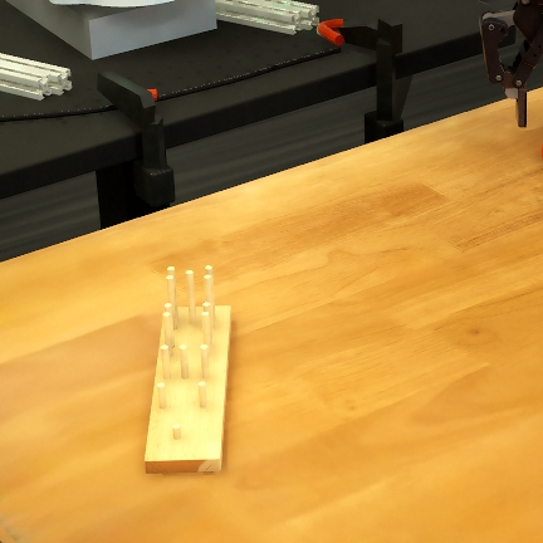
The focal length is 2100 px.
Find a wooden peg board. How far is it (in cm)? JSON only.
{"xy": [202, 355], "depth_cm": 152.1}
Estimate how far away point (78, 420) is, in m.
1.504
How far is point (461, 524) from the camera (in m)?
1.381
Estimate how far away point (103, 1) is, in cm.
201.7
